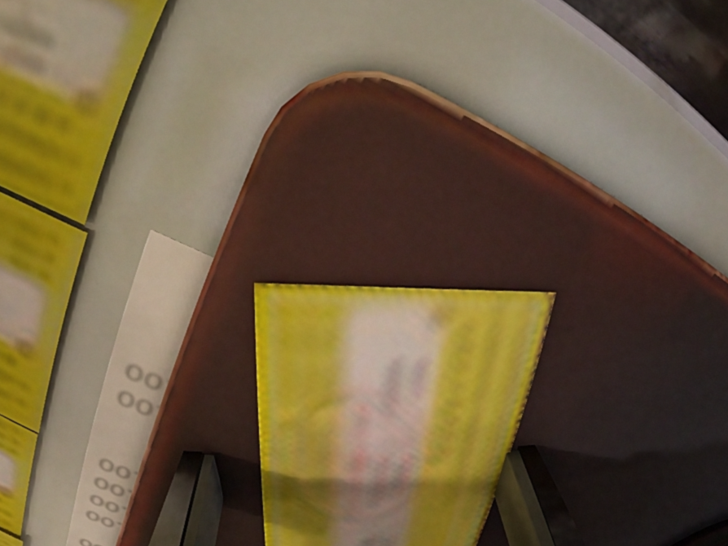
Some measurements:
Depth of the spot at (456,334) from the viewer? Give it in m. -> roughly 0.096 metres
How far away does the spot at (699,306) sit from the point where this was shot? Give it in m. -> roughly 0.100 metres
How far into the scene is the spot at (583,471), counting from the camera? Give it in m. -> roughly 0.118 metres
